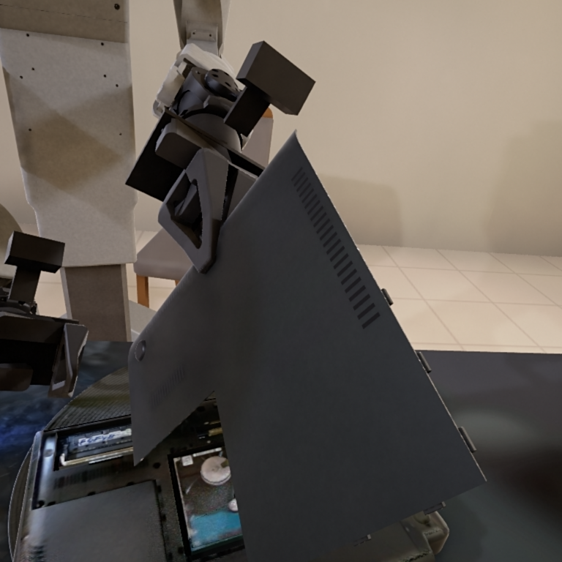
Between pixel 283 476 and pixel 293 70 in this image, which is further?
pixel 293 70

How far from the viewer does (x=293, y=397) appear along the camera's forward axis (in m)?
0.168

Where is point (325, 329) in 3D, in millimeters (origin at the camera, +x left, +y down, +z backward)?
(-18, 19, -163)

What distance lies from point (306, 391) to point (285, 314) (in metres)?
0.036

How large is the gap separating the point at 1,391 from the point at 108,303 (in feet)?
1.257

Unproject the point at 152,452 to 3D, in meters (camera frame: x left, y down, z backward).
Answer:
(0.126, 0.168, -0.403)

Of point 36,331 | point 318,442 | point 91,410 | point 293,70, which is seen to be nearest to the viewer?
point 318,442

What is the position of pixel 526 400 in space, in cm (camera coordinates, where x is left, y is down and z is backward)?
(-34.8, 17.0, -58.2)

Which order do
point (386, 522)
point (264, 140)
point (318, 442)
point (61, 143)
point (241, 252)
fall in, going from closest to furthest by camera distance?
point (386, 522), point (318, 442), point (241, 252), point (61, 143), point (264, 140)

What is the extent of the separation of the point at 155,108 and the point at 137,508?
38.0cm

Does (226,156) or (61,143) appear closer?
(226,156)

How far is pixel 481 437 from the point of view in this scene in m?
0.511

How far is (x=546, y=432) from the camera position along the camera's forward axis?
532mm

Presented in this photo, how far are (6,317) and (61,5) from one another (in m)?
0.488

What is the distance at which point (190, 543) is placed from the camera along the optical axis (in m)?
0.330

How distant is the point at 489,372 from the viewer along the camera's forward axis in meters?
0.632

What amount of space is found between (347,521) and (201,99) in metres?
0.344

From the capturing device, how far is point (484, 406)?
1.844ft

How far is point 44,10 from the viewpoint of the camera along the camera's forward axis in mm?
584

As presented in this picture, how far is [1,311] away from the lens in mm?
364

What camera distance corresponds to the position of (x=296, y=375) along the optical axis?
170 millimetres

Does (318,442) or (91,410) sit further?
(91,410)

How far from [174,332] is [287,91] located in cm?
17.1
